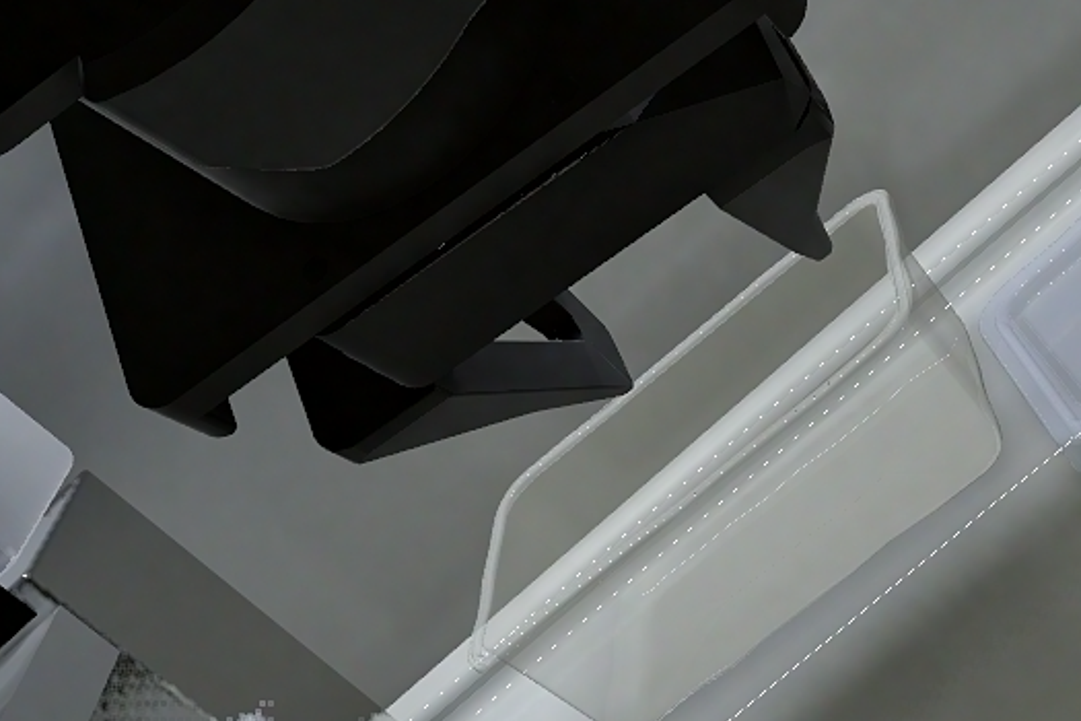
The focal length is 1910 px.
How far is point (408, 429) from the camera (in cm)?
27.3
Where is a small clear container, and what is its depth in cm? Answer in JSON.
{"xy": [670, 497], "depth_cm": 49.7}
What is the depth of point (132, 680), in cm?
40.8
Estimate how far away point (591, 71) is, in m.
0.237
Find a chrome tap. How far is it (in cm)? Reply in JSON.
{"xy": [13, 600], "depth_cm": 39.8}
